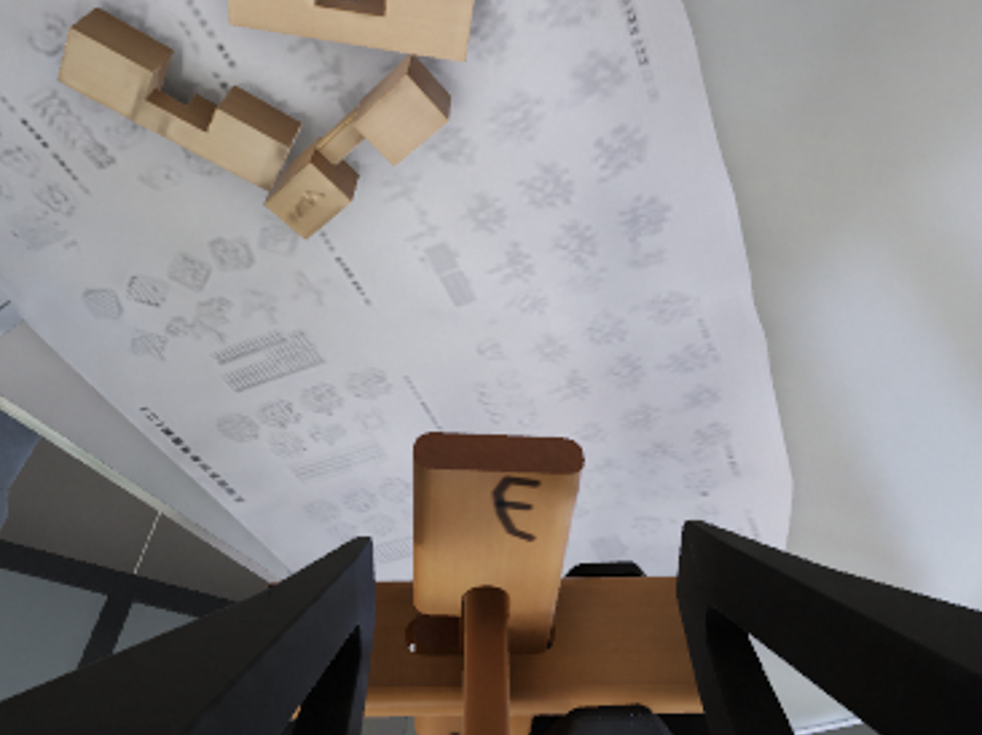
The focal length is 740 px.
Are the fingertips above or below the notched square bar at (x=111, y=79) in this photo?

below

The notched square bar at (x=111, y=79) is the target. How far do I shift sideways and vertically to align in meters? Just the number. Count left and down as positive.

[+0.121, -0.078]

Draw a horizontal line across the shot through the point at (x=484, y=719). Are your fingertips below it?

no

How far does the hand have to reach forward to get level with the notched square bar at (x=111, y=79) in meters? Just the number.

0.141

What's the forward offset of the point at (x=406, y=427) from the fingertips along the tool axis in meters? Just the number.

0.227

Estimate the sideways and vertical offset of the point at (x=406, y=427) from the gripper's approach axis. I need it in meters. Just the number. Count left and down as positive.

[+0.043, +0.077]

